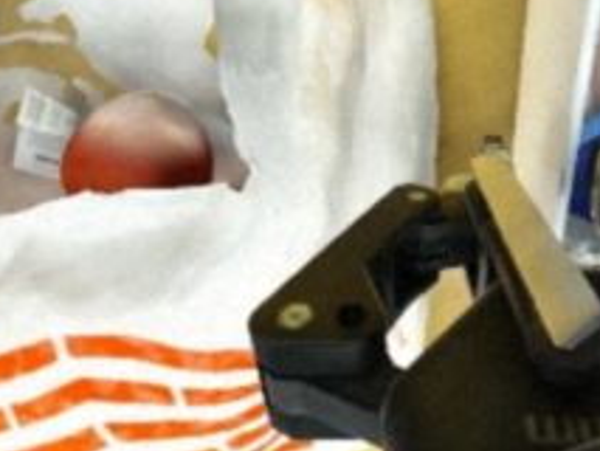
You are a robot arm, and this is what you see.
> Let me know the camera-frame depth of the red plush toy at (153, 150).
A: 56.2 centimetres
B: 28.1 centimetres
B
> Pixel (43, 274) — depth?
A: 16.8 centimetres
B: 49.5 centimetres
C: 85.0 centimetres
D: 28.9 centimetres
D
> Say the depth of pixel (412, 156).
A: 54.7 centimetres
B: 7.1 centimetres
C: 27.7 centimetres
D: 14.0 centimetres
C
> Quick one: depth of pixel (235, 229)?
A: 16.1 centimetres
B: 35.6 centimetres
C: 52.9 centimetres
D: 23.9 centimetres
D
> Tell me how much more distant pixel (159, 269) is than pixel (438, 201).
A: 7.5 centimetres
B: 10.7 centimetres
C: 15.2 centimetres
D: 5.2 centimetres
C
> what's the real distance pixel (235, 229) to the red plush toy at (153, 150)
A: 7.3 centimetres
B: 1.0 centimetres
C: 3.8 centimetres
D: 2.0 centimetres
A
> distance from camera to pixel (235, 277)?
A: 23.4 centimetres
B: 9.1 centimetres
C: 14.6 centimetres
A
